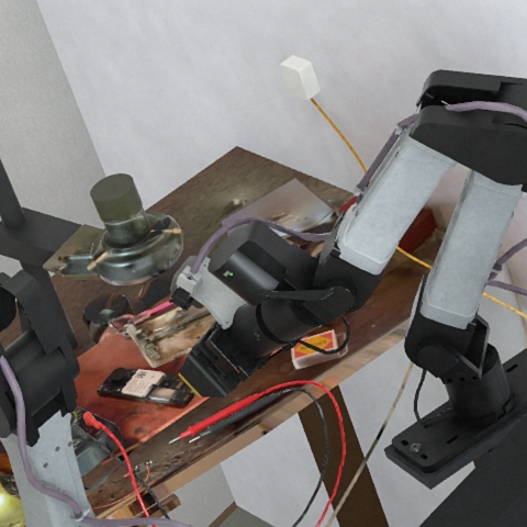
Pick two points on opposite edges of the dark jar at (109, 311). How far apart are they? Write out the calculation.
Physical span: about 5.8 cm
Opposite edges: (86, 327), (128, 299)
Span in the image = sqrt((128 - 86)^2 + (327 - 299)^2) = 50 px
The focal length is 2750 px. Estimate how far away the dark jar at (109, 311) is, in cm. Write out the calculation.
Depth = focal length * physical span / span in the image = 2750 * 5.8 / 50 = 319.0 cm
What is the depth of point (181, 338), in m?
3.090
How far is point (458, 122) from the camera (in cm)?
258.9
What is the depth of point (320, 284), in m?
2.751
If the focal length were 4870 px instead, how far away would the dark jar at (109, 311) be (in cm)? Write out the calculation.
Depth = focal length * physical span / span in the image = 4870 * 5.8 / 50 = 564.9 cm
